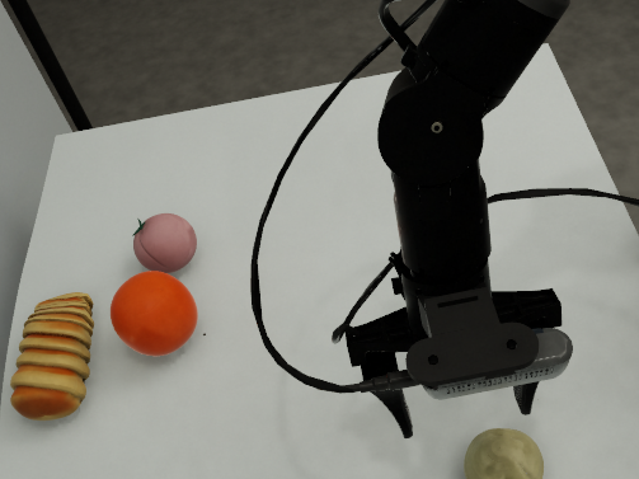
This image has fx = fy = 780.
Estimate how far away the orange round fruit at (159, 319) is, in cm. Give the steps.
Actual span ≈ 7.7 cm
Opposite edges: (123, 283), (184, 344)
Span in pixels = sqrt((184 - 123)^2 + (344 - 283)^2) = 86 px
Depth = focal length * actual span / span in pixels = 780 * 7.7 / 86 = 69.8 cm
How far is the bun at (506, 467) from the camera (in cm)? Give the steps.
Actual span ≈ 6.0 cm
Opposite edges: (464, 467), (543, 467)
Span in pixels = 543 - 464 = 79 px
Depth = focal length * actual span / span in pixels = 780 * 6.0 / 79 = 59.2 cm
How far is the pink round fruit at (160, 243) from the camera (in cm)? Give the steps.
Actual span ≈ 6.1 cm
Opposite edges: (133, 243), (196, 243)
Span in pixels = 196 - 133 = 63 px
Depth = focal length * actual span / span in pixels = 780 * 6.1 / 63 = 75.5 cm
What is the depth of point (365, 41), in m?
2.29
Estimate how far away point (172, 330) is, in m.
0.69
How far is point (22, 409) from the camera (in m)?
0.68
